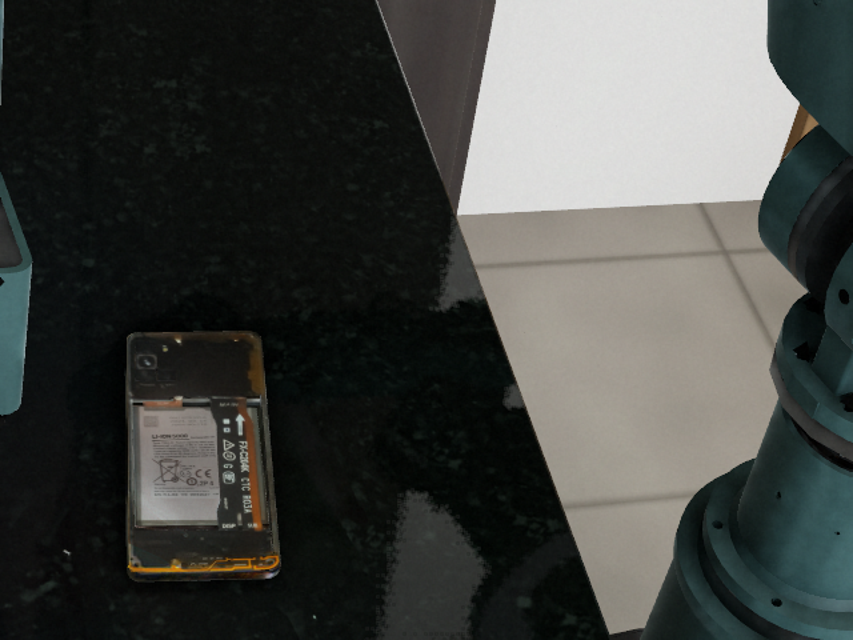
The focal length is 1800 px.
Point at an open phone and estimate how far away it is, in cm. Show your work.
Position in the image: (239, 371)
Opposite edges: (125, 457), (271, 455)
Size in pixels = sqrt((271 - 125)^2 + (457 - 455)^2) = 146 px
Physical size: about 7.1 cm
Distance = focal length * physical size / size in pixels = 1800 * 7.1 / 146 = 87.5 cm
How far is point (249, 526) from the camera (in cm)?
85.2
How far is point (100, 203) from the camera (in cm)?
101.9
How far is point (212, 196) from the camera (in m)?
1.04
